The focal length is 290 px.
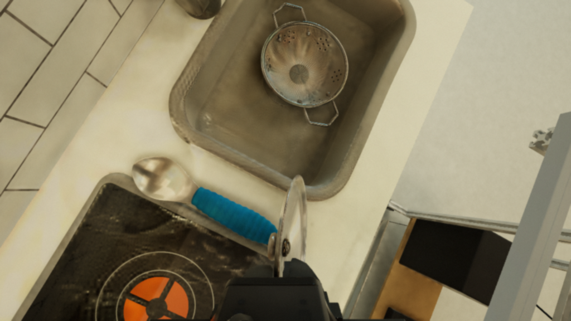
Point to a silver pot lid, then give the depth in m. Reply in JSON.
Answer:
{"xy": [284, 239], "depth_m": 0.186}

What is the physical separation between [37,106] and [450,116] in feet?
3.93

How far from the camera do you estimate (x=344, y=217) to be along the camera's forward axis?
0.889ft

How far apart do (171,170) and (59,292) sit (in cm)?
12.4

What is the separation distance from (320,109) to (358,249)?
0.552 ft

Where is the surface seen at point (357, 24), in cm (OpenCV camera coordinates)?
(9.2, -17.2, 36.2)

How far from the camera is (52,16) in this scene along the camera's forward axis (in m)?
0.17

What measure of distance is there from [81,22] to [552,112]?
156.1 centimetres

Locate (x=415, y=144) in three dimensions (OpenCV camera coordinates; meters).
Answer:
(0.476, -0.060, 1.045)

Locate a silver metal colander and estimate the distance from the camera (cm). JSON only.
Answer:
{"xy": [300, 54], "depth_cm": 34.8}

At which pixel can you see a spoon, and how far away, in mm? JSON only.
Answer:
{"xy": [150, 171], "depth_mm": 245}

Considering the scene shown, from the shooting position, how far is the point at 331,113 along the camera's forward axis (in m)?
0.35

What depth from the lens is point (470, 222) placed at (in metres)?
0.67

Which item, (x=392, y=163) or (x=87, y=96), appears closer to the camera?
(x=87, y=96)

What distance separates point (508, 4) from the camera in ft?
3.86

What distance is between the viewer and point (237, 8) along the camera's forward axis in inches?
10.70

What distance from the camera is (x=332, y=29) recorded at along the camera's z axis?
361 mm

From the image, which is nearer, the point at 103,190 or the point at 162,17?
the point at 103,190

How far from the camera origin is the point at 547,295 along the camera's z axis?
1.07m

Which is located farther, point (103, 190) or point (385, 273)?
point (385, 273)
